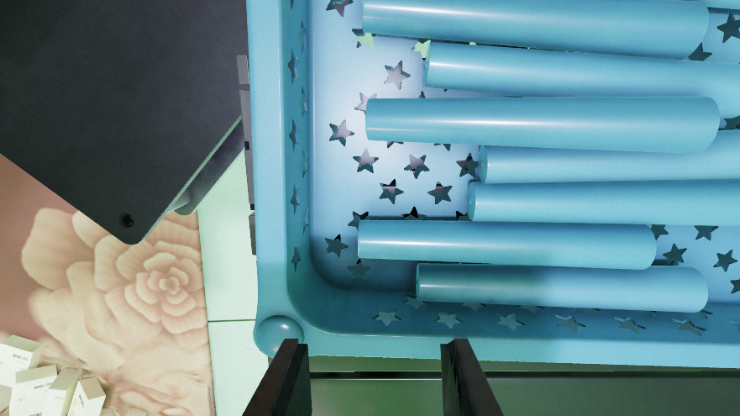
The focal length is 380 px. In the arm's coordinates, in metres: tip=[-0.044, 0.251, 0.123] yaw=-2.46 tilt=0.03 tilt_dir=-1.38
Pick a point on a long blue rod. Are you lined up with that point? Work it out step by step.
Long blue rod: pixel (592, 28)
Spot straight below the gripper: (377, 271)
Error right in the picture ≈ 0.083 m
Error up in the picture ≈ 0.109 m
Picture right, in the arm's axes = (cos(yaw), sin(yaw)) = (cos(-2.46), sin(-2.46)) = (-0.777, -0.630)
Picture up, in the arm's axes = (-sin(yaw), cos(yaw)) = (0.630, -0.777)
Move = error right × picture right + error up × picture up = 0.083 × (-0.777, -0.630) + 0.109 × (0.630, -0.777) = (0.004, -0.137) m
New position = tip + move = (-0.044, 0.251) + (0.004, -0.137) = (-0.040, 0.114) m
Distance to move = √(0.004² + (-0.137)²) = 0.137 m
Lined up (within 0.02 m)? 0.137 ≥ 0.02, so no
